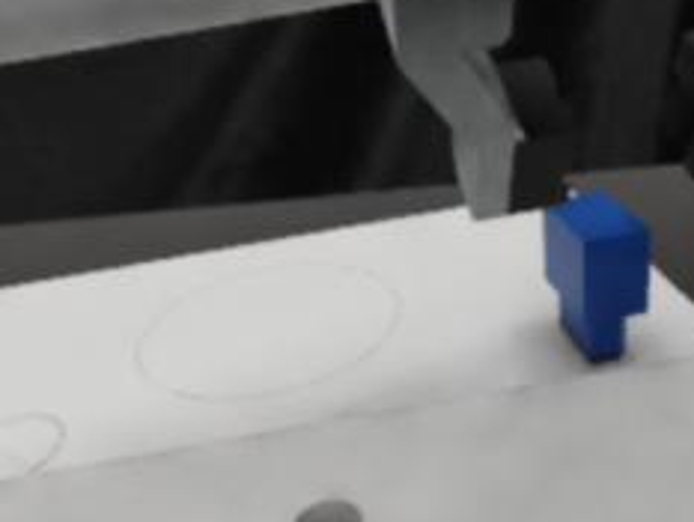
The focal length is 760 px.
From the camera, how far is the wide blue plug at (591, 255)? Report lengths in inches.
5.1 inches

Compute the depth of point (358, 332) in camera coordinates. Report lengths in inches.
6.5 inches

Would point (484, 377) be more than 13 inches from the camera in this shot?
no

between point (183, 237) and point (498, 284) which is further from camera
point (183, 237)

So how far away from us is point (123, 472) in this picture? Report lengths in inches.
4.4 inches

